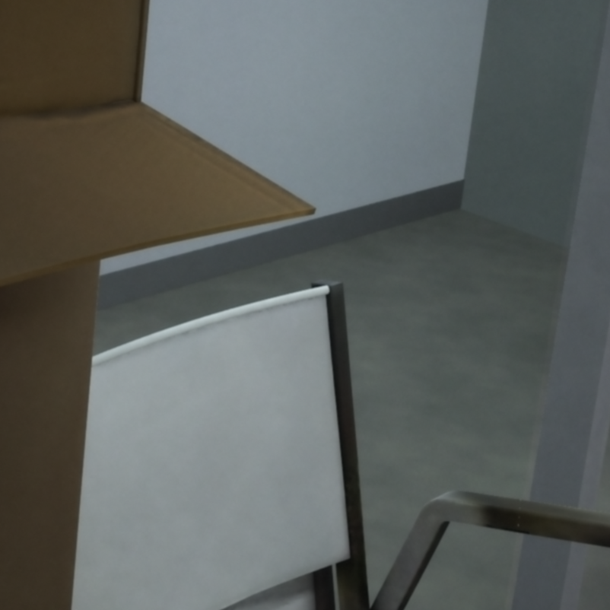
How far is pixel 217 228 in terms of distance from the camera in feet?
3.366

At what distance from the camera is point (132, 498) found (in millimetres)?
1793

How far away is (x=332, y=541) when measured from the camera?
2012 mm

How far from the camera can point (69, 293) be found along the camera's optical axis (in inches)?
46.96

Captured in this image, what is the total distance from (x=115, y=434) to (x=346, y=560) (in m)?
0.380

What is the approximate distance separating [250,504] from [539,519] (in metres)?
0.291

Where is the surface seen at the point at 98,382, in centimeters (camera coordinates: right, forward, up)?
(-19.1, 174.6, -7.1)

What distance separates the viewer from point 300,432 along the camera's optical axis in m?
1.963

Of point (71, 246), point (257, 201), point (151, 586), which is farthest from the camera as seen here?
point (151, 586)

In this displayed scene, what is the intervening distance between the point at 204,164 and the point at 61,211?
0.136m

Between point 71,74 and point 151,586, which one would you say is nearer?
point 71,74

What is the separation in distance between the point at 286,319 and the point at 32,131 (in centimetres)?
87.2

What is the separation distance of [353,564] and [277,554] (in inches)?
4.41

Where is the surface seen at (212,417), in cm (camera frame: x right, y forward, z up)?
(-9.1, 187.2, -11.2)

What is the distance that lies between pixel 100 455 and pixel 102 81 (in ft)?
2.224

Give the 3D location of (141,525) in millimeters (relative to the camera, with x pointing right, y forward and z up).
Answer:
(-156, 1806, -211)

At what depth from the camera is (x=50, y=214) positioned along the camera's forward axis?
3.230 ft

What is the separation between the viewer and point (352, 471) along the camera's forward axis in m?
2.012

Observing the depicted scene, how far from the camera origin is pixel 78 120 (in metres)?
1.113

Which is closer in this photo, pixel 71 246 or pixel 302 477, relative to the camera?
pixel 71 246

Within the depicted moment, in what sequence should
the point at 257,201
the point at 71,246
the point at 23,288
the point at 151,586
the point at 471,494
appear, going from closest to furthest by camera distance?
the point at 71,246 → the point at 257,201 → the point at 23,288 → the point at 151,586 → the point at 471,494

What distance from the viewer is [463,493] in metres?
1.969
